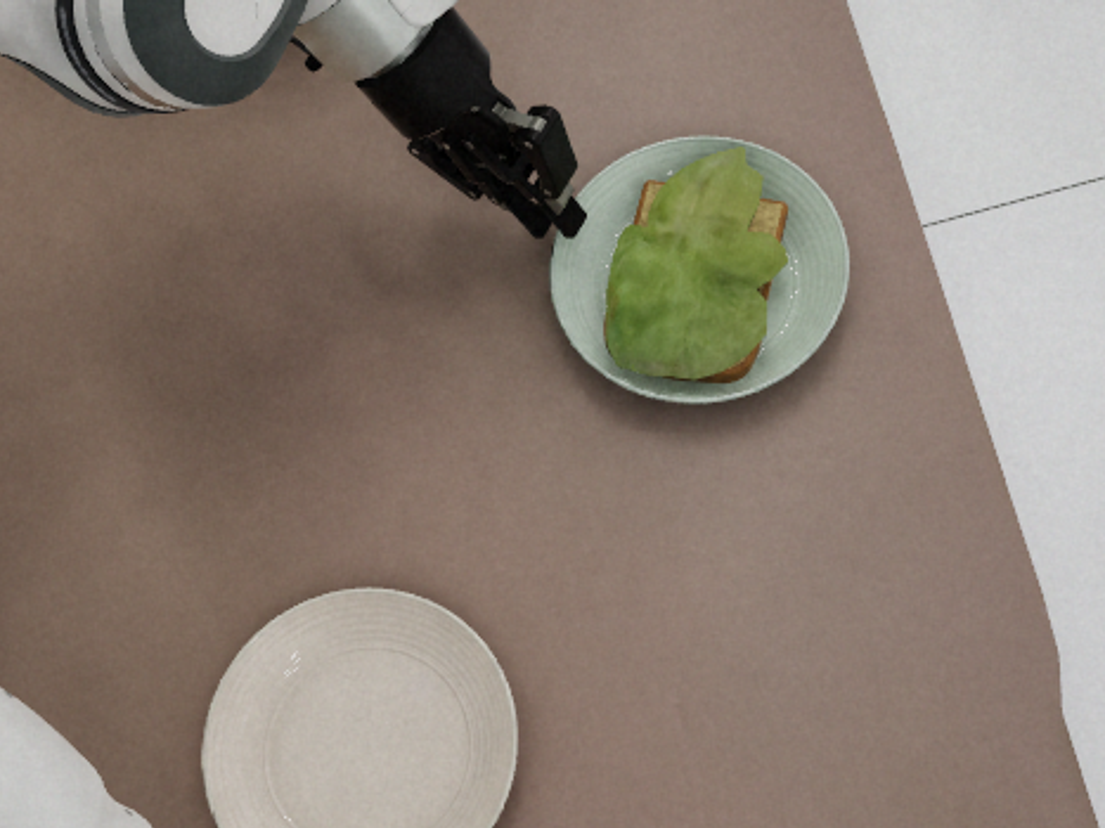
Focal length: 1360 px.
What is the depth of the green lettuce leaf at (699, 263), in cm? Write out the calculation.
True span ≈ 10.6 cm
Edges: (618, 239), (766, 283)
Span in pixels = sqrt((766 - 618)^2 + (283 - 239)^2) = 154 px
Depth = focal length * true span / span in pixels = 1360 * 10.6 / 154 = 93.6 cm
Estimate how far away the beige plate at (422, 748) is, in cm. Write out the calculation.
True span ≈ 20.0 cm
Edges: (201, 748), (518, 748)
Span in pixels = 518 - 201 = 317 px
Depth = focal length * true span / span in pixels = 1360 * 20.0 / 317 = 85.8 cm
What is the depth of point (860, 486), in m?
0.885
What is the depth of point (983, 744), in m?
0.829
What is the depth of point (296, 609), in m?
0.874
